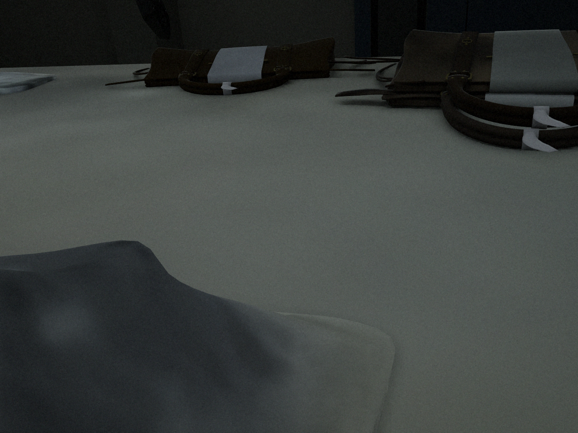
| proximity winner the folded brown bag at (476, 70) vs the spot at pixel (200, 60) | The folded brown bag at (476, 70). |
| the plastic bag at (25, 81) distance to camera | 48.7 inches. |
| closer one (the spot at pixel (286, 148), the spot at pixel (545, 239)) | The spot at pixel (545, 239). |
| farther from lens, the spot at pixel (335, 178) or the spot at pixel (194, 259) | The spot at pixel (335, 178). |
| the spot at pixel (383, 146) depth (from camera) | 26.1 inches. |
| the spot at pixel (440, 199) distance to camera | 20.1 inches. |
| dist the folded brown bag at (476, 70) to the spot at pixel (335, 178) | 15.2 inches. |
